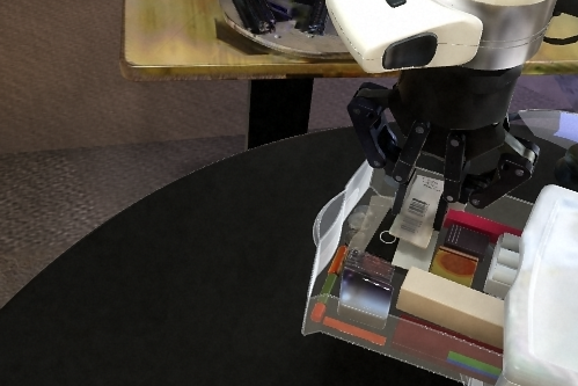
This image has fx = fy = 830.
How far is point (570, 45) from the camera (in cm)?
114.2
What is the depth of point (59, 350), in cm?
67.8
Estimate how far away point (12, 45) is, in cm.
207.7
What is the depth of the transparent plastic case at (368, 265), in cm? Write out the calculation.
Actual span ~ 3.7 cm
Endpoints: (347, 258), (393, 274)
Apparent span = sqrt((393 - 347)**2 + (274 - 258)**2) = 49 px
Distance from the camera = focal length * actual span / apparent span = 830 * 3.7 / 49 = 62.7 cm
